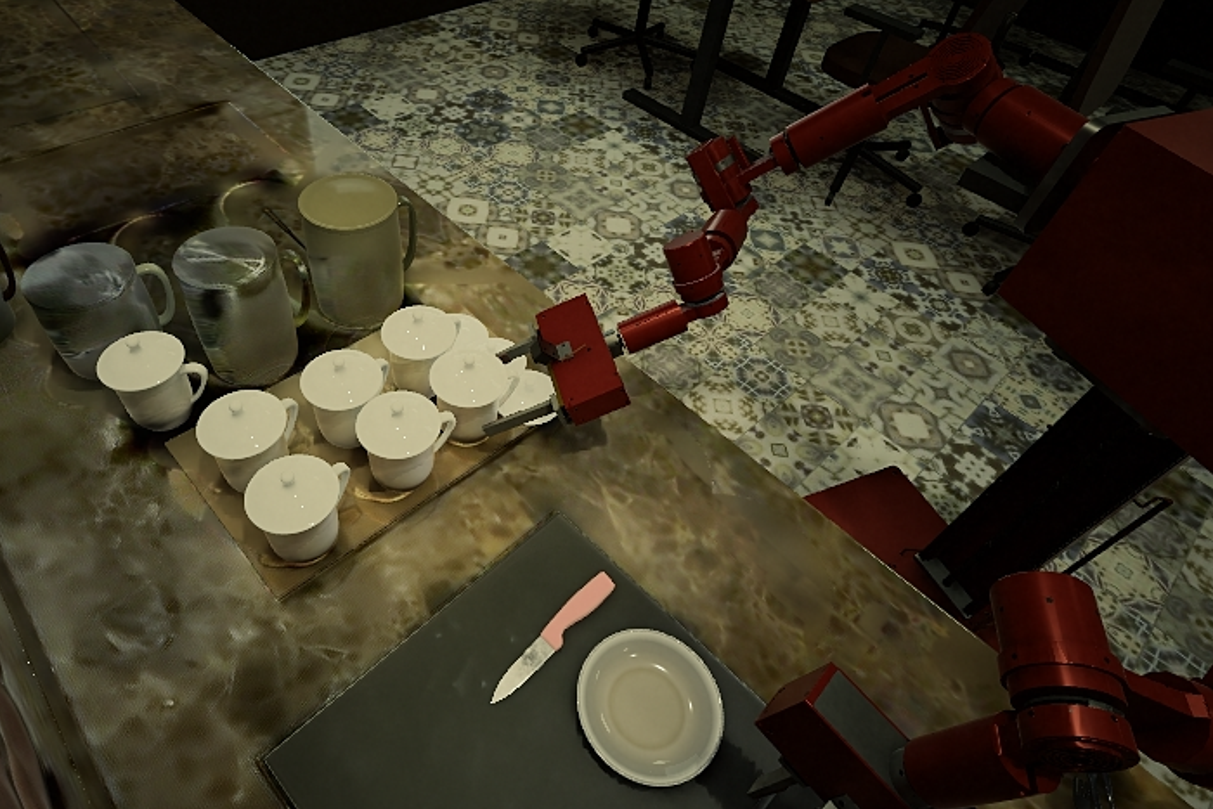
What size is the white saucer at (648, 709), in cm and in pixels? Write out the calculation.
True size ~ 14.6 cm
Opposite edges: (587, 739), (711, 677)
Size in pixels = sqrt((711 - 587)**2 + (739 - 677)**2) = 139 px
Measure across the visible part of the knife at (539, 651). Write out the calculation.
True size ~ 18.4 cm
Opposite edges: (492, 703), (608, 576)
Size in pixels = sqrt((608 - 492)**2 + (703 - 576)**2) = 172 px
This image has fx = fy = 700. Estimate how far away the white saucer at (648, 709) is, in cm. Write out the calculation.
Depth = focal length * true size / size in pixels = 700 * 14.6 / 139 = 73.5 cm
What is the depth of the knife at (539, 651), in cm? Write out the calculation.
Depth = focal length * true size / size in pixels = 700 * 18.4 / 172 = 74.9 cm
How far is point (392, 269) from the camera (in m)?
1.008
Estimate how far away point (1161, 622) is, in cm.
172.1
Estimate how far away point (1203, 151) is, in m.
0.677
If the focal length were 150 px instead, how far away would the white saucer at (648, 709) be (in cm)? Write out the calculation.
Depth = focal length * true size / size in pixels = 150 * 14.6 / 139 = 15.8 cm
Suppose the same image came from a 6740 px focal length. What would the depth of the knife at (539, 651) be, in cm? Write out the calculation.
Depth = focal length * true size / size in pixels = 6740 * 18.4 / 172 = 721.0 cm
